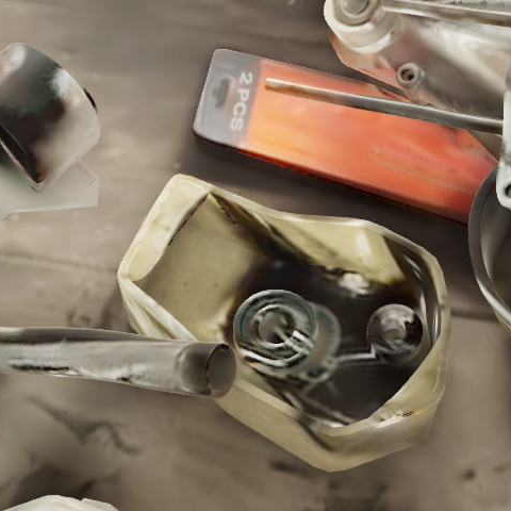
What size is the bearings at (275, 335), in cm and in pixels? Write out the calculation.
Physical size ≈ 4.7 cm
Edge pixels: (275, 289), (275, 374)
Apparent size = 374 - 289 = 85 px
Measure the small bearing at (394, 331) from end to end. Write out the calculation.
Physical size ≈ 3.2 cm
Edge pixels: (394, 304), (394, 363)
Apparent size = 363 - 304 = 59 px
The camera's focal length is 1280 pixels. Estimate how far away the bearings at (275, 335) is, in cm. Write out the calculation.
Distance from the camera = focal length * physical size / apparent size = 1280 * 4.7 / 85 = 70.8 cm
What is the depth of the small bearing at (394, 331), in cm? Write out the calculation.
Distance from the camera = focal length * physical size / apparent size = 1280 * 3.2 / 59 = 69.4 cm
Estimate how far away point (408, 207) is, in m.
0.729
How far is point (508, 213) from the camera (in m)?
0.706
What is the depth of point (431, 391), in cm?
62.3
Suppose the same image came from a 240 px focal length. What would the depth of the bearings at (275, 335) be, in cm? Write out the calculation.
Distance from the camera = focal length * physical size / apparent size = 240 * 4.7 / 85 = 13.3 cm
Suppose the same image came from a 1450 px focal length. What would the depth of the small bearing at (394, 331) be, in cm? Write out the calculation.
Distance from the camera = focal length * physical size / apparent size = 1450 * 3.2 / 59 = 78.6 cm
